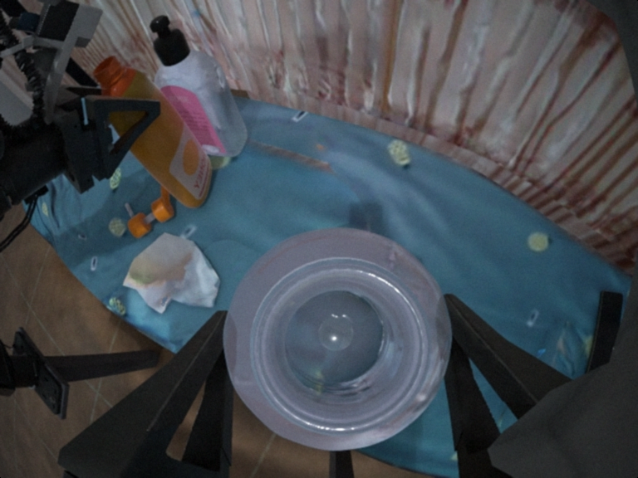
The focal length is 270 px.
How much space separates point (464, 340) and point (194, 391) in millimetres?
85

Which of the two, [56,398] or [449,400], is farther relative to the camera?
[56,398]

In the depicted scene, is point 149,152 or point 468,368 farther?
point 149,152

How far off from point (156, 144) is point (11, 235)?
0.555ft

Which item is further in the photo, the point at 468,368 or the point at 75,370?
the point at 75,370

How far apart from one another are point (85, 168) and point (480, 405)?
0.859ft

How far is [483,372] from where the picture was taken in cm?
6.4

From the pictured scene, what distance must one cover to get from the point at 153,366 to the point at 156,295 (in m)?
0.568

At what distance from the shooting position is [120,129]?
185 mm

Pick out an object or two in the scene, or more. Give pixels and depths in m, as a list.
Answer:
- white tissue (156, 273): 0.325 m
- orange bottle (189, 163): 0.288 m
- clear plastic bottle (287, 310): 0.054 m

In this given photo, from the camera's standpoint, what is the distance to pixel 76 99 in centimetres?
12.5

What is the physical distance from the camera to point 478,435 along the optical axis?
70mm

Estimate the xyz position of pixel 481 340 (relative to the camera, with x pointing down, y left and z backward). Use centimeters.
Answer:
(3.0, -4.8, -6.7)

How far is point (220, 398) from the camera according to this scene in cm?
8.4

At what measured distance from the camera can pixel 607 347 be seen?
0.249 metres

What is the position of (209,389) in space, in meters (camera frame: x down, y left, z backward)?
(0.056, 0.040, -0.085)

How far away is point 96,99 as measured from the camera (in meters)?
0.126

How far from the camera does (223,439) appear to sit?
2.97 inches
